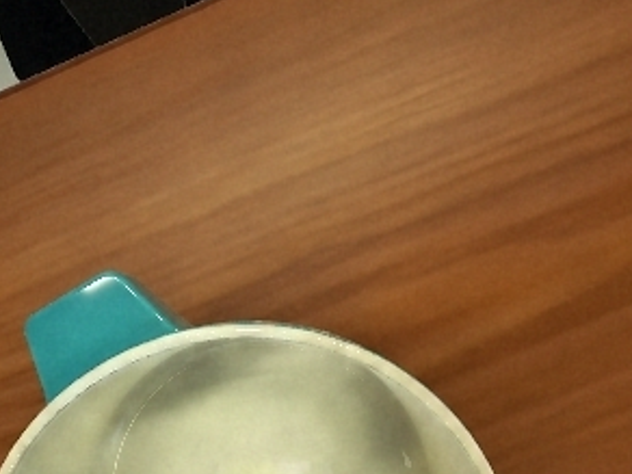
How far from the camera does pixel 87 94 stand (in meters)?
0.160

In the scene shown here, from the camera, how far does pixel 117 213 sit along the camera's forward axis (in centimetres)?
15.3

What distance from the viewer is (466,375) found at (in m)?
0.151

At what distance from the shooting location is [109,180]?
0.508 ft

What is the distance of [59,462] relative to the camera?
102 mm

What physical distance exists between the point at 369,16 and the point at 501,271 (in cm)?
9.7

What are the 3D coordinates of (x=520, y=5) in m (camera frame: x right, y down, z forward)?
(0.066, -0.068, 0.175)

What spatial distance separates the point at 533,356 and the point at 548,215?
1.94 inches

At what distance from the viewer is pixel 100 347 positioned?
9.1cm

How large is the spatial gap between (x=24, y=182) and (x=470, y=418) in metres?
0.178

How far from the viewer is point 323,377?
14.4 centimetres

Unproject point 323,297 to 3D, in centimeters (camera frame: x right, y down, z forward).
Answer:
(0.1, 2.6, 15.2)

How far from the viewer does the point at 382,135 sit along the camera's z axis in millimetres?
164

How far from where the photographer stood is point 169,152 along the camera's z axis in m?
0.158

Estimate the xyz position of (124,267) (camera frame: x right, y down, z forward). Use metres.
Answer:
(-0.069, 0.015, 0.150)

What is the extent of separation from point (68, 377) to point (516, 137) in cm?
15.8
